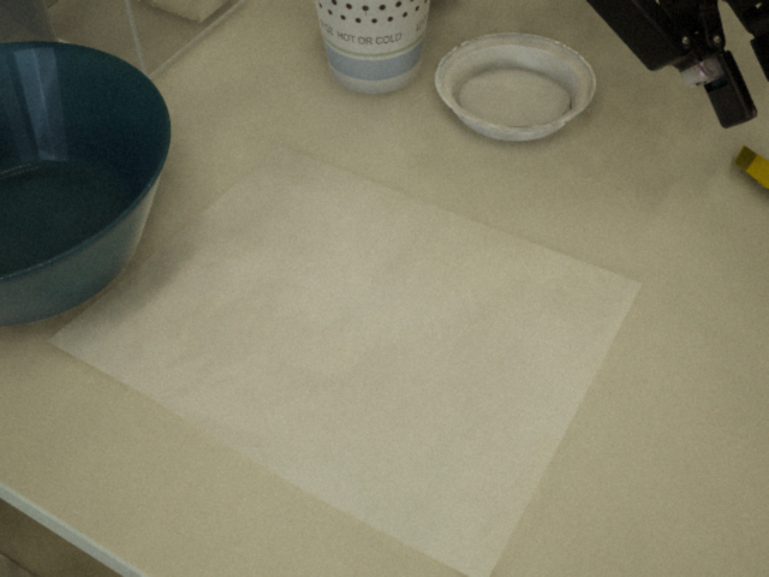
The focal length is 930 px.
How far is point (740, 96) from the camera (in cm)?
47.7
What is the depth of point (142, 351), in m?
0.447
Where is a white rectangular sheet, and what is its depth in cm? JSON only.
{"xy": [482, 378], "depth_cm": 43.4}
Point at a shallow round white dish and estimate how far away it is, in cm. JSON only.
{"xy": [505, 72], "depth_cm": 58.1}
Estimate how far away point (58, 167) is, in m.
0.530
